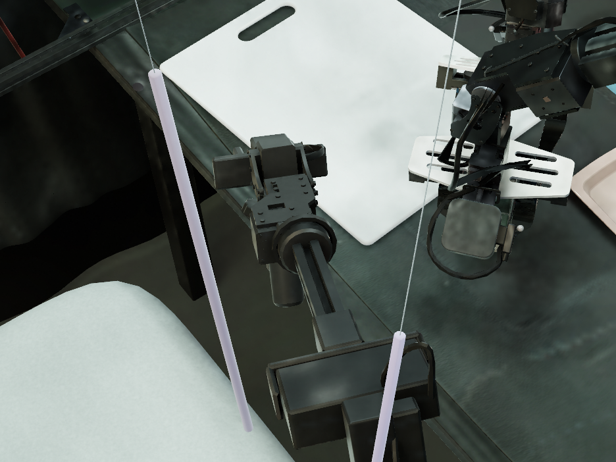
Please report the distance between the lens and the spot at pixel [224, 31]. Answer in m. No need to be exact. 1.5 meters
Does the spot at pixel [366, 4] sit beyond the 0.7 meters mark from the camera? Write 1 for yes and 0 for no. 1
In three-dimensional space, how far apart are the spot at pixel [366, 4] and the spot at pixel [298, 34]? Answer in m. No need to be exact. 0.1 meters
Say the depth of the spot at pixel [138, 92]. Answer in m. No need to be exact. 1.5 meters
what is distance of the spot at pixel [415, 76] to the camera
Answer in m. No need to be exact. 1.4 meters
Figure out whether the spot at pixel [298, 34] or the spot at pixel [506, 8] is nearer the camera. The spot at pixel [506, 8]
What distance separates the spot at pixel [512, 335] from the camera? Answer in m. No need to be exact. 1.2 meters
